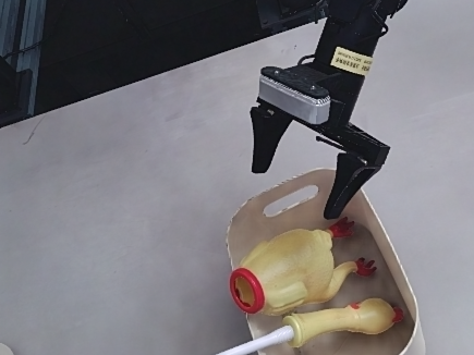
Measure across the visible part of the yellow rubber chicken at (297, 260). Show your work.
Real size ≈ 8.5 cm
Endpoints: (289, 231), (310, 303)
Size in the image = √((310 - 289)² + (303 - 231)²) = 75 px
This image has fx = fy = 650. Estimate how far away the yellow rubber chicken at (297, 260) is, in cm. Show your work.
Distance = focal length · real size / size in the image = 650 · 8.5 / 75 = 73.7 cm
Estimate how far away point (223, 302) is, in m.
0.90
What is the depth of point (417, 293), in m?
0.82
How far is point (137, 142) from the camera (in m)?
1.12
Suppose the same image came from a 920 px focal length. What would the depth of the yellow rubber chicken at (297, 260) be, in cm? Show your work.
Distance = focal length · real size / size in the image = 920 · 8.5 / 75 = 104.3 cm
